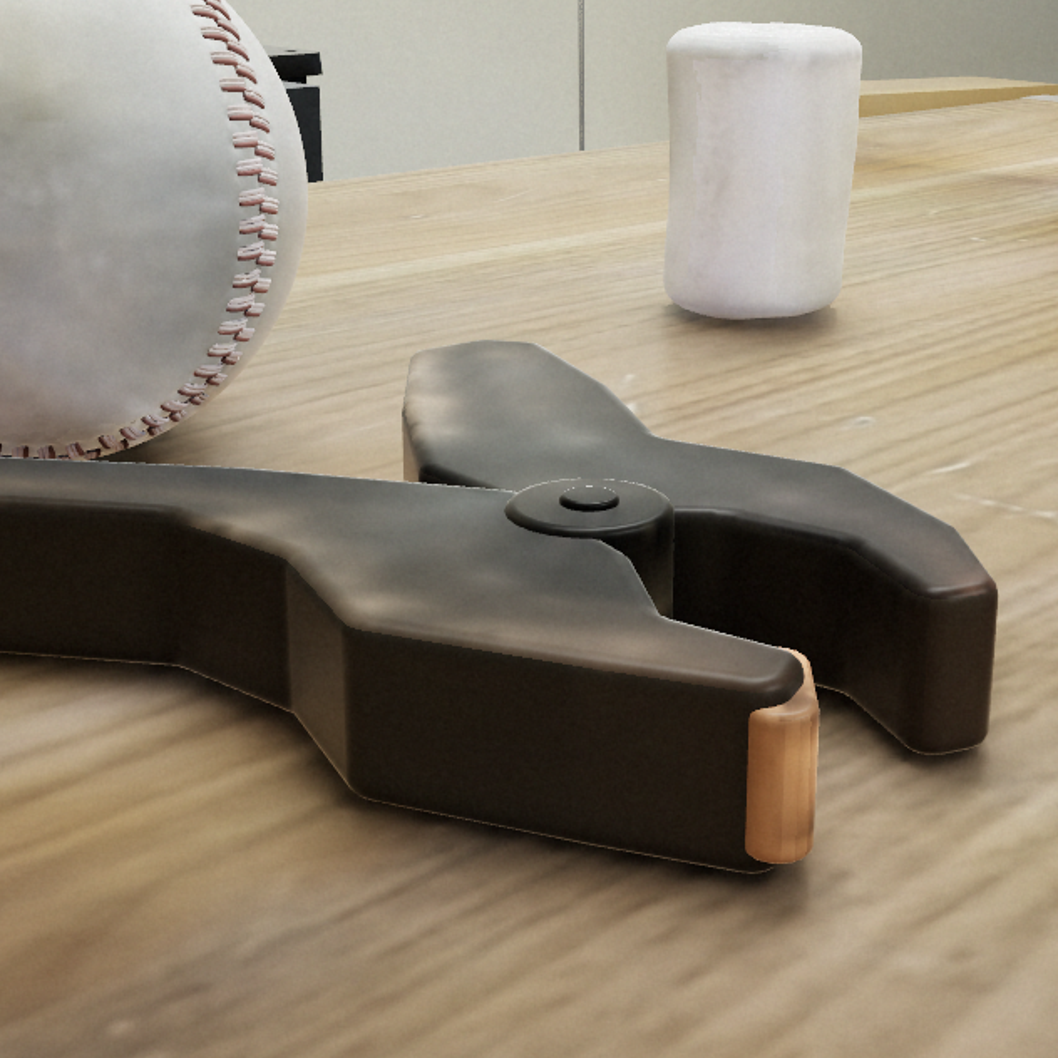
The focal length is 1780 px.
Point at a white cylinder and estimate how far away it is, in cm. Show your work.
Position in the image: (735, 250)
Edge pixels: (760, 317), (764, 23)
Size in the image = sqrt((764 - 760)^2 + (317 - 23)^2) = 294 px
Actual size ≈ 5.3 cm
Distance = focal length * actual size / size in the image = 1780 * 5.3 / 294 = 32.1 cm
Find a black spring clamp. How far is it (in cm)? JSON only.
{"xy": [452, 630], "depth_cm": 14.7}
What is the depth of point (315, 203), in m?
0.457
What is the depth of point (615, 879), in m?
0.143
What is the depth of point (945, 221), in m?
0.440
